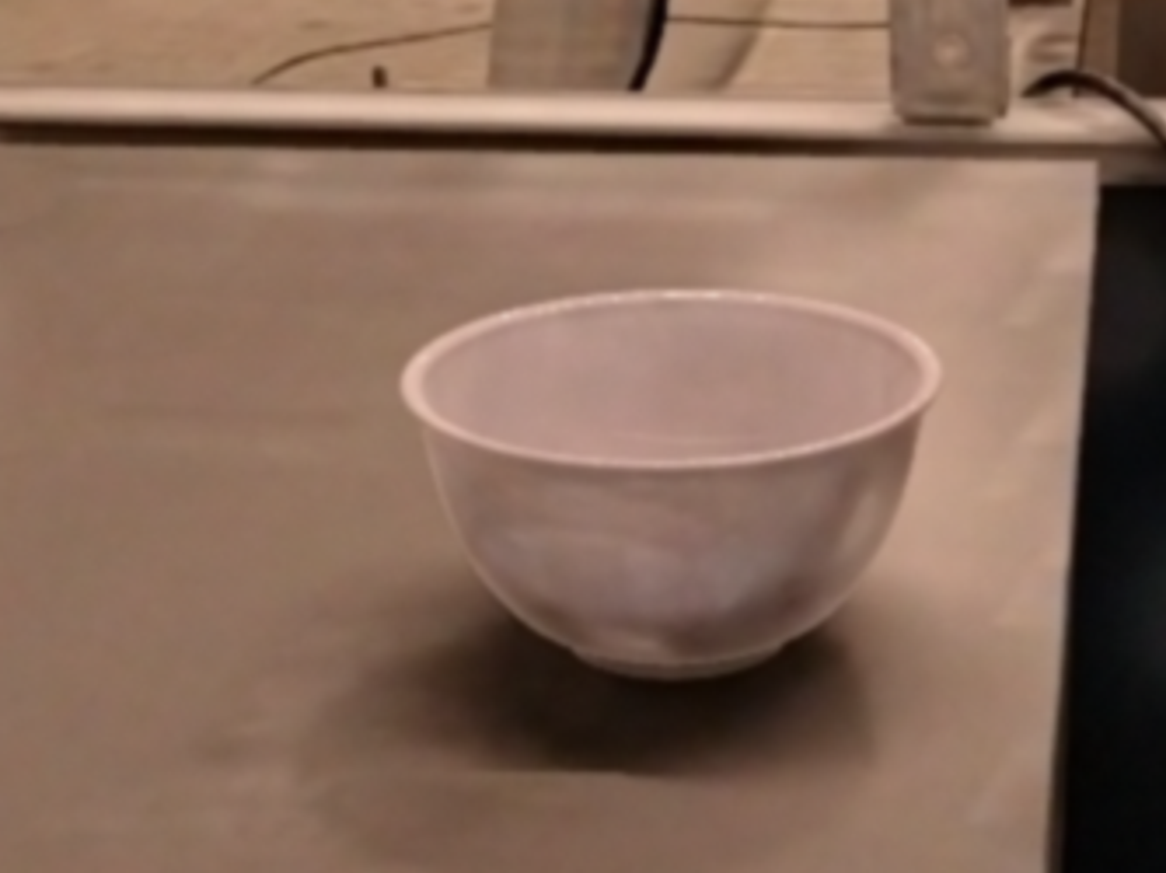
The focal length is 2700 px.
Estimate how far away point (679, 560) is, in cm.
59.7
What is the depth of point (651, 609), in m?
0.607
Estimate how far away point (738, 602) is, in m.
0.608
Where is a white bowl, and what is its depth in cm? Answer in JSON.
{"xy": [647, 476], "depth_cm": 58.4}
